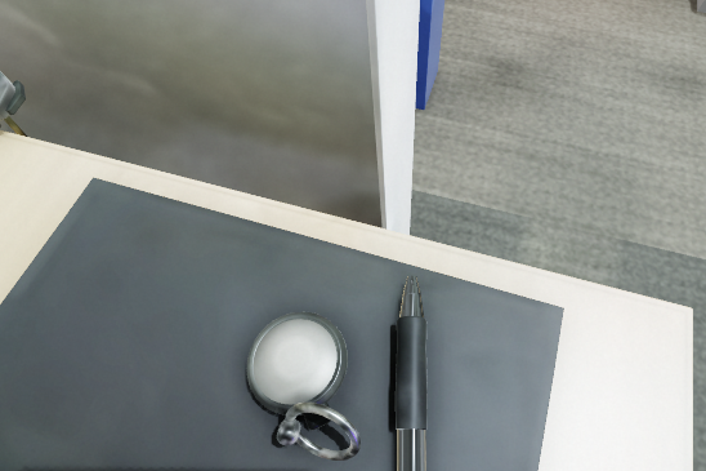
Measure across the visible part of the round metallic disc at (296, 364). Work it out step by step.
Real size ≈ 4.8 cm
Opposite edges: (289, 313), (310, 452)
Size in pixels = sqrt((310 - 289)^2 + (452 - 313)^2) = 141 px
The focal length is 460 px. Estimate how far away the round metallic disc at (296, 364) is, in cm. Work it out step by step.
Distance from the camera = focal length * real size / size in pixels = 460 * 4.8 / 141 = 15.7 cm
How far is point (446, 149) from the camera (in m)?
1.17
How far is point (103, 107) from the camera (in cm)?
44.1
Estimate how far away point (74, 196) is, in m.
0.22
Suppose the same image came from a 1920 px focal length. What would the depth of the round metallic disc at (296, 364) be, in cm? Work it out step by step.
Distance from the camera = focal length * real size / size in pixels = 1920 * 4.8 / 141 = 65.4 cm
